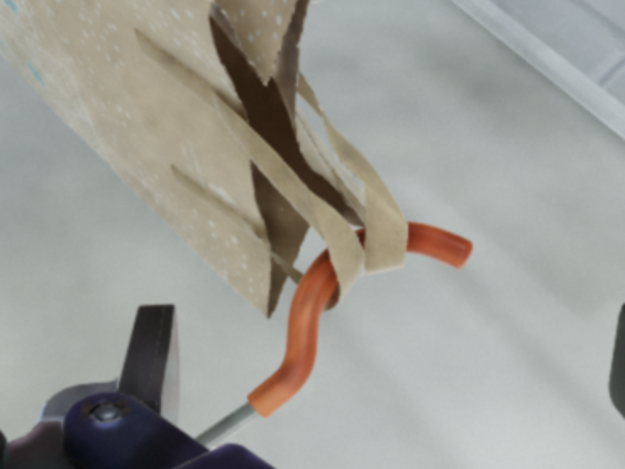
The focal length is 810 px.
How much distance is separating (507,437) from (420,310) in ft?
0.509

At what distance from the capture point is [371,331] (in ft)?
2.714

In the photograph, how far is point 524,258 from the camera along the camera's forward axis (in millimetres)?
986

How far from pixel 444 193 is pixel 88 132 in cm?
55.2

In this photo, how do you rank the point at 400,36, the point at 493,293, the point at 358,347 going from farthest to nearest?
the point at 400,36 > the point at 493,293 > the point at 358,347

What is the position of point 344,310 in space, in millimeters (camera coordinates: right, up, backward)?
(32, -78, -835)

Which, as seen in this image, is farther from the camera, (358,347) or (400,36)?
(400,36)

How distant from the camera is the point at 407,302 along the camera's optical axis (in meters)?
0.872

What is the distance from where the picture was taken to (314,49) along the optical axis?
1176mm

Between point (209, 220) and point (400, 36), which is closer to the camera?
point (209, 220)

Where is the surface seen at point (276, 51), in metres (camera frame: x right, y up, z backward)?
(-0.016, 0.080, -0.352)

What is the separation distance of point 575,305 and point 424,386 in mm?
255

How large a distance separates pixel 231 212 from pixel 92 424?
1.176 feet

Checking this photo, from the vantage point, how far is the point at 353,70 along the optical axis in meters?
1.168

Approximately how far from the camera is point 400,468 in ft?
2.377

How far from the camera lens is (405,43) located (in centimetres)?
127.1

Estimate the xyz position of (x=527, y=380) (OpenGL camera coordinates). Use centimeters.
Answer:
(21.7, -14.8, -84.8)

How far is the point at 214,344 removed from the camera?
75.2 centimetres

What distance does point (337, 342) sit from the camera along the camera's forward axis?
0.802 metres

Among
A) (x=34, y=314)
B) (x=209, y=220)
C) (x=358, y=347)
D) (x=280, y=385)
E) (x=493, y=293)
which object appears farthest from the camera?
(x=493, y=293)

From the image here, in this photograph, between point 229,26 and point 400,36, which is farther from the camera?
point 400,36

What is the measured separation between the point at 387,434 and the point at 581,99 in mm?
759

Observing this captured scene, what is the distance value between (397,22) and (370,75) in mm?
185
